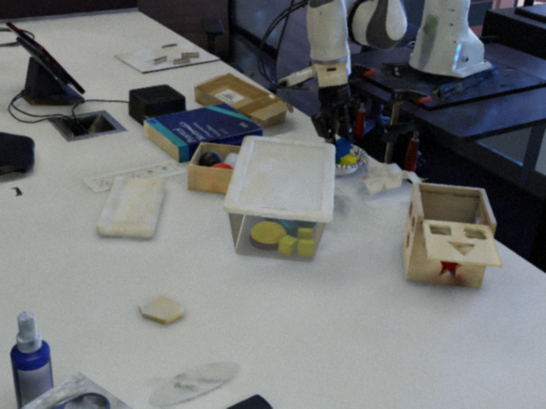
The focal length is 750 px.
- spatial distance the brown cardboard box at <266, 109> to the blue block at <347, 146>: 33 centimeters
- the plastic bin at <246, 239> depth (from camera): 143 centimeters
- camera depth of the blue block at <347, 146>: 175 centimeters
